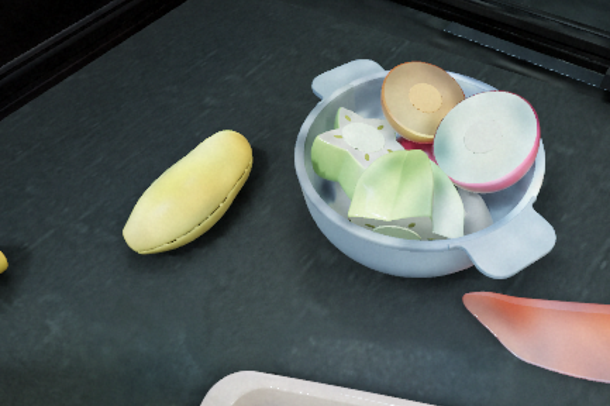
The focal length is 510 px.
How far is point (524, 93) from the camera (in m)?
0.350
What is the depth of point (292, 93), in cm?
35.4
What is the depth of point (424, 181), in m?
0.214
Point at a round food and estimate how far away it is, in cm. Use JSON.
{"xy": [496, 131], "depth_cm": 23.3}
